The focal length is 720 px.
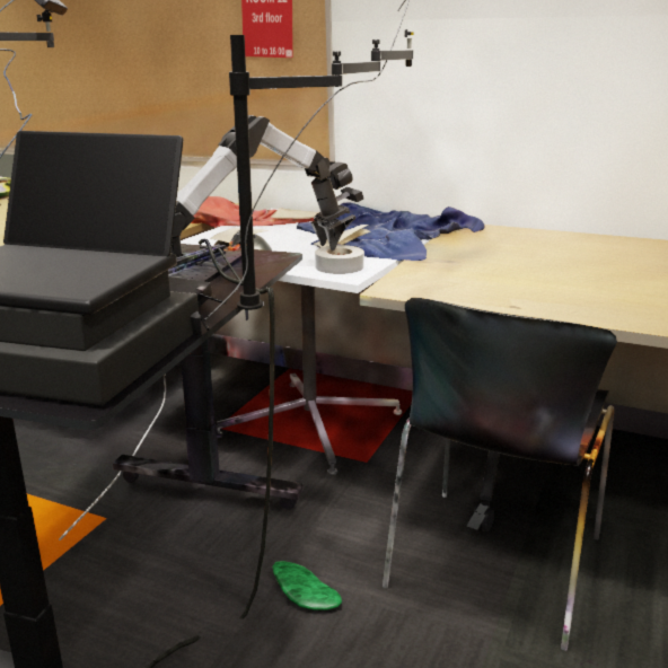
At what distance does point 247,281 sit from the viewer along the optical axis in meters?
1.579

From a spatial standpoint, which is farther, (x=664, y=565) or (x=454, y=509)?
(x=454, y=509)

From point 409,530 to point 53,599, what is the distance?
991 millimetres

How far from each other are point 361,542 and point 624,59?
66.94 inches

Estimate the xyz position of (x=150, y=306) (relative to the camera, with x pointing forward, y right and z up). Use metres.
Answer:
(1.352, -0.342, 0.052)

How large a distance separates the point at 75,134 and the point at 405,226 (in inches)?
55.57

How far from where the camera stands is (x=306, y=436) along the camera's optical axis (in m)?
2.666

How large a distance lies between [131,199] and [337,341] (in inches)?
69.11

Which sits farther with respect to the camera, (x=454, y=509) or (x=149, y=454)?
(x=149, y=454)

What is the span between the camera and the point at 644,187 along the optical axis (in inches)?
93.39

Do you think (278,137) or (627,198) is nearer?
(278,137)

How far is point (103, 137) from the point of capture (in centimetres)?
142.2

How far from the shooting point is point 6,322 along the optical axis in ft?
3.883

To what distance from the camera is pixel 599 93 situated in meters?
2.332

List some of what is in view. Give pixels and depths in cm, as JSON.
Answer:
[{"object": "green elongated blob", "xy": [290, 574], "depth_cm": 193.1}, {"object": "laptop", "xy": [116, 207], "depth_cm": 140.5}, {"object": "chair", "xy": [509, 387], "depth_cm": 158.2}, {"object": "grey tape roll", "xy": [333, 263], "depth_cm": 208.9}]

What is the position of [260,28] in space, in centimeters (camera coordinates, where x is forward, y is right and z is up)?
(273.1, -28.0, 115.5)

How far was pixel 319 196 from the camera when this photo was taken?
83.24 inches

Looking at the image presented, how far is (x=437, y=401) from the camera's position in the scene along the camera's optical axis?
5.585 feet
